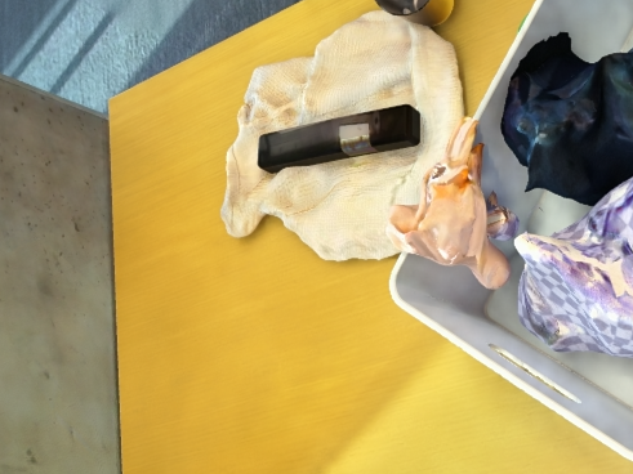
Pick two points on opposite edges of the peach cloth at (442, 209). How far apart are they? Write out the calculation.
Physical span ≈ 9.1 cm
Edge pixels: (386, 222), (484, 201)
Span in pixels = sqrt((484 - 386)^2 + (222 - 201)^2) = 100 px
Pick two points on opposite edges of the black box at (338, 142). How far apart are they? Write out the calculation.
Physical span ≈ 4.8 cm
Edge pixels: (334, 118), (342, 159)
Span in pixels = sqrt((342 - 334)^2 + (159 - 118)^2) = 42 px
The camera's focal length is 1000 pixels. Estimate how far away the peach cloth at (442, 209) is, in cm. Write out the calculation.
Distance = focal length * physical span / span in pixels = 1000 * 9.1 / 100 = 91.0 cm
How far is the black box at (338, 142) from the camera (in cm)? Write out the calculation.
Distance = focal length * physical span / span in pixels = 1000 * 4.8 / 42 = 114.3 cm
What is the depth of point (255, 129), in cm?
122.3
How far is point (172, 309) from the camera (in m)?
1.285
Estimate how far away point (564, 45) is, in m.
0.953
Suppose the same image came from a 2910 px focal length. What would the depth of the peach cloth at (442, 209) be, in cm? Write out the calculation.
Distance = focal length * physical span / span in pixels = 2910 * 9.1 / 100 = 264.8 cm
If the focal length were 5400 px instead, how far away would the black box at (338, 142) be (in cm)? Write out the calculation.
Distance = focal length * physical span / span in pixels = 5400 * 4.8 / 42 = 617.1 cm
